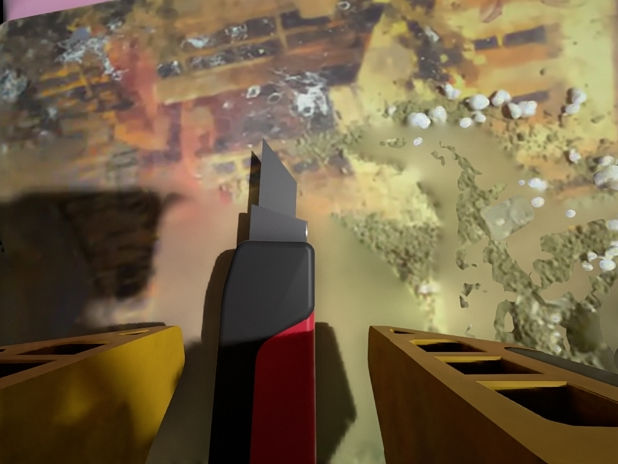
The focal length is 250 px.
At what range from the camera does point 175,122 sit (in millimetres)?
107

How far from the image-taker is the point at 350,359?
92 millimetres

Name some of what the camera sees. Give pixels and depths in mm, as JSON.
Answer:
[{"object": "red utility knife", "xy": [279, 413], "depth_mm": 74}]

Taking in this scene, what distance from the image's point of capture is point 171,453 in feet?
0.29

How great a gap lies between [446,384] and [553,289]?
0.10 m

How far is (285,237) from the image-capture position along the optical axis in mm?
89

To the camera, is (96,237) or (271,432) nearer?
(271,432)

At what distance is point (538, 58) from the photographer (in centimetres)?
11.1

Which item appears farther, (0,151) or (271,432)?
(0,151)

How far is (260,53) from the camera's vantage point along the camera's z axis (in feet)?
0.37

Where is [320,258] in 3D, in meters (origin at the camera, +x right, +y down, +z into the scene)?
(0.004, 0.010, 0.098)

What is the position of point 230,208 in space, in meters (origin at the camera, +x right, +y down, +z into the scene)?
(-0.032, -0.010, 0.101)

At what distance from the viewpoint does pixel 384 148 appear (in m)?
0.10

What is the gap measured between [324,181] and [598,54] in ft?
0.45

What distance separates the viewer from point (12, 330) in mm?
95

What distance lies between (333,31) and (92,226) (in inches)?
5.32

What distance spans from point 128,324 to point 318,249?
0.08m
